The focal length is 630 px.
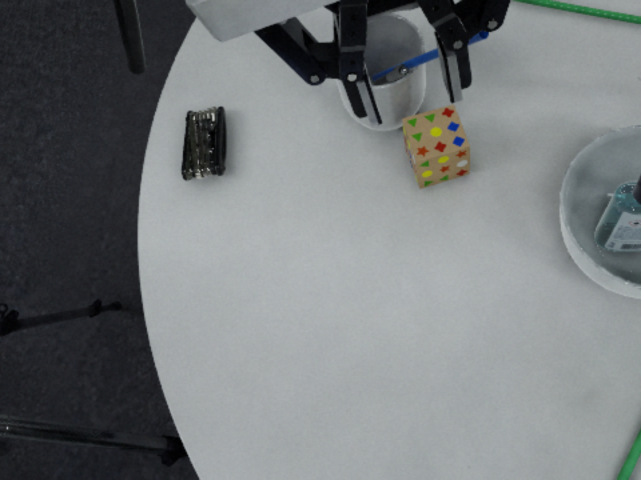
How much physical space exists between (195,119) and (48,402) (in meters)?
0.99

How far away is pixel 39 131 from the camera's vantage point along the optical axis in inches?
69.09

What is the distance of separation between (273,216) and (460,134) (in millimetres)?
210

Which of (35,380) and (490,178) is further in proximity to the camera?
(35,380)

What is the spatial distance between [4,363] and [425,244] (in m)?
1.24

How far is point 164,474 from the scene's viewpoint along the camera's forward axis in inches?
51.65

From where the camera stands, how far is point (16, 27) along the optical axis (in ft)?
6.37

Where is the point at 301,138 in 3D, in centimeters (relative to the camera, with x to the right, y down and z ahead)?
(-2.1, -11.3, 69.8)

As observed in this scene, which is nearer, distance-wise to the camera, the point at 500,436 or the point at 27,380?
the point at 500,436

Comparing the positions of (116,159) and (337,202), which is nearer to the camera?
(337,202)

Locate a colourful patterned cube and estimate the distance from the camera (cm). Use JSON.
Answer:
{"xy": [441, 151], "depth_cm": 59.5}

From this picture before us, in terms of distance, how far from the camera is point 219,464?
1.872ft

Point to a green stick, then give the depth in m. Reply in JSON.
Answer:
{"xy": [606, 14], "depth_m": 0.680}

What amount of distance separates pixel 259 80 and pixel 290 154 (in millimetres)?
112

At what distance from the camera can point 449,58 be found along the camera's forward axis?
320 mm

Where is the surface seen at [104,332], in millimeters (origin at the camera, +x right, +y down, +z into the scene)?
(-496, 214, 1469)

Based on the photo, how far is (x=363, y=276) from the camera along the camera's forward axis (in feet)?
2.02

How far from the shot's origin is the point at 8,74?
6.121ft

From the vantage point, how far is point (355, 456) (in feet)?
1.81
